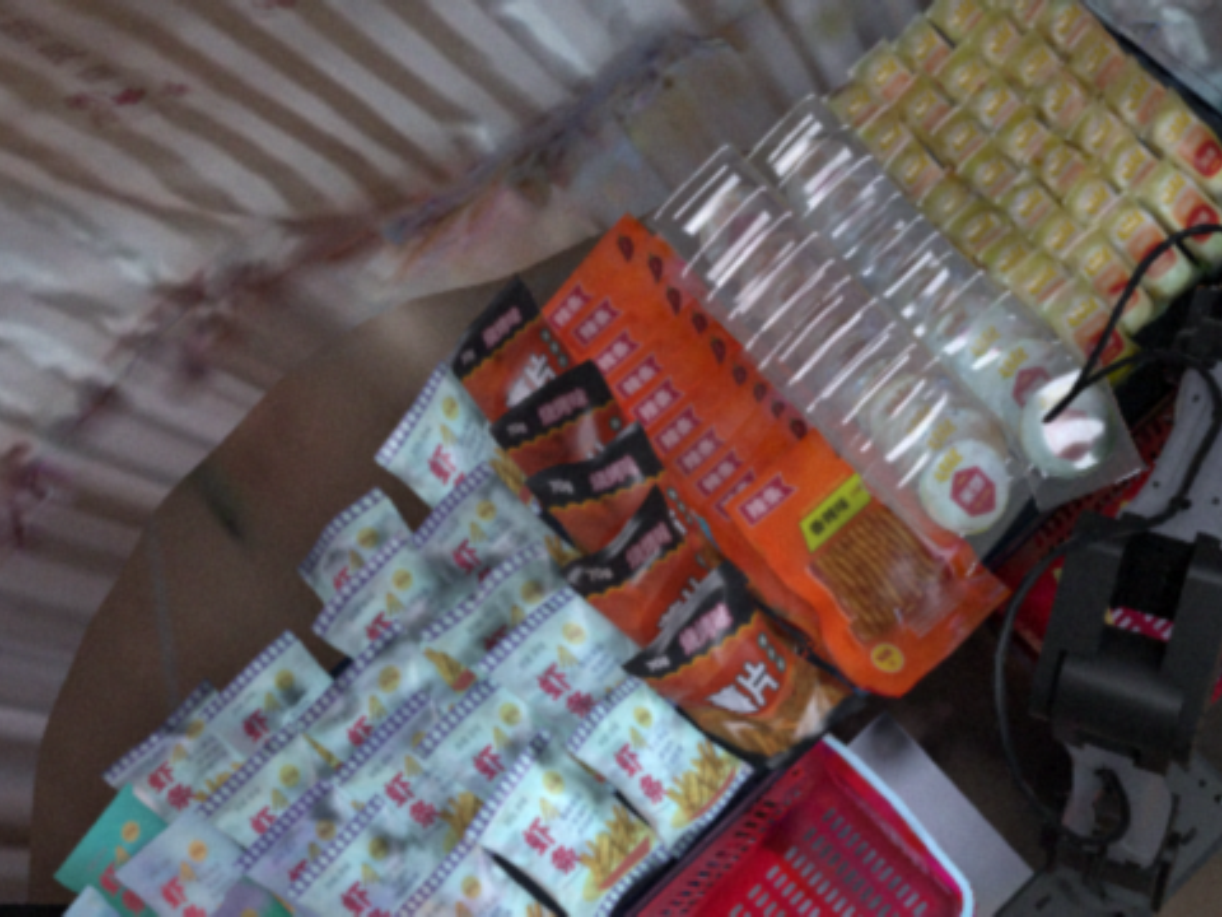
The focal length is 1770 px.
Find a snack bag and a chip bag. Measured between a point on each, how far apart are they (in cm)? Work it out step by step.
Snack bag: pixel (207, 872), depth ~ 149.3 cm
Chip bag: pixel (793, 701), depth ~ 138.0 cm
Gap in the image plane ~ 51.0 cm
Depth gap = 149.3 - 138.0 = 11.3 cm
Straight-line distance = sqrt(gap in the image plane**2 + depth gap**2) = sqrt(51.0**2 + 11.3**2) = 52.2 cm
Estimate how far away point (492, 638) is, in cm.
144.3
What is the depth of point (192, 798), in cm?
153.8
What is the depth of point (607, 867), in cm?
141.5
